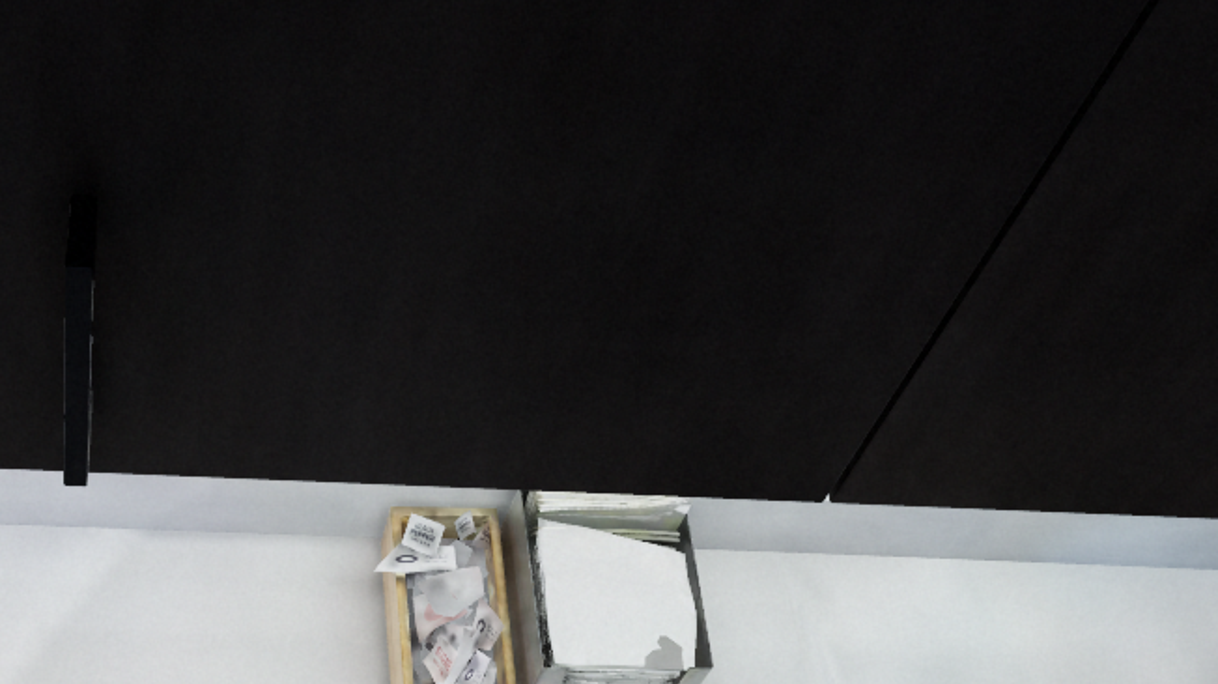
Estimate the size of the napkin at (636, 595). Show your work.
Physical span ≈ 12.1 cm
Opposite edges: (545, 591), (692, 598)
Apparent span = √((692 − 545)² + (598 − 591)²) = 147 px
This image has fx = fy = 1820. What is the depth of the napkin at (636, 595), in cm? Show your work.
Distance from the camera = focal length × physical span / apparent span = 1820 × 12.1 / 147 = 149.8 cm
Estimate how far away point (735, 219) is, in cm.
73.1
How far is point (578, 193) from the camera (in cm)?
70.8
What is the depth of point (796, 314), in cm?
78.9
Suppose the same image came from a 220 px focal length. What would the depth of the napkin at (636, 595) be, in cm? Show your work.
Distance from the camera = focal length × physical span / apparent span = 220 × 12.1 / 147 = 18.1 cm
